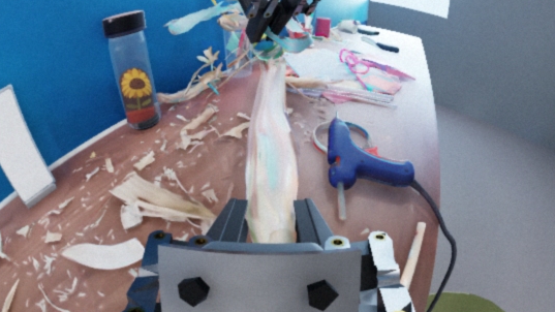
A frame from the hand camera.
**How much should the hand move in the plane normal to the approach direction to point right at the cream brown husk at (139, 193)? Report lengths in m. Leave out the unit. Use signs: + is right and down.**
-0.154, 0.027

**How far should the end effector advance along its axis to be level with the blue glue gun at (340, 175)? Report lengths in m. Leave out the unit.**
0.099

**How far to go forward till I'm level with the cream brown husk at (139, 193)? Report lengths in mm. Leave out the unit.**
80

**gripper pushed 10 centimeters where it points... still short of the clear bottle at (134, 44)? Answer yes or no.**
yes

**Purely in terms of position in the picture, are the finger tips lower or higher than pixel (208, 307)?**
higher

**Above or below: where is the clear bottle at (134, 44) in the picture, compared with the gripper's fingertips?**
above

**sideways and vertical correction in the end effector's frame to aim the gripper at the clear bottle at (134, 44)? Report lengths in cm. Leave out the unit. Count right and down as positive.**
-20.0, -16.3

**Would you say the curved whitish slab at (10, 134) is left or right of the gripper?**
left

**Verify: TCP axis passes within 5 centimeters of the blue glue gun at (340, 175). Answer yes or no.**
no

